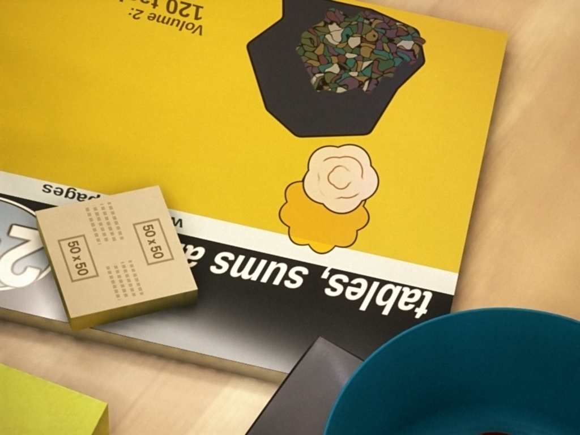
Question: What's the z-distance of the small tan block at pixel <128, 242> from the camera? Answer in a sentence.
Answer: The small tan block at pixel <128, 242> sits about 70.9 cm away.

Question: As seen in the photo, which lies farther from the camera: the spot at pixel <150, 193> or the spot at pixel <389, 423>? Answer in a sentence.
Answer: The farther one is the spot at pixel <150, 193>.

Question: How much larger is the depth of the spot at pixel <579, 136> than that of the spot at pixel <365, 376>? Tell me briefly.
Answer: Around 21.4 cm deeper.

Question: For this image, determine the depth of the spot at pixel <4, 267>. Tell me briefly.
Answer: Somewhere near 71.3 cm.

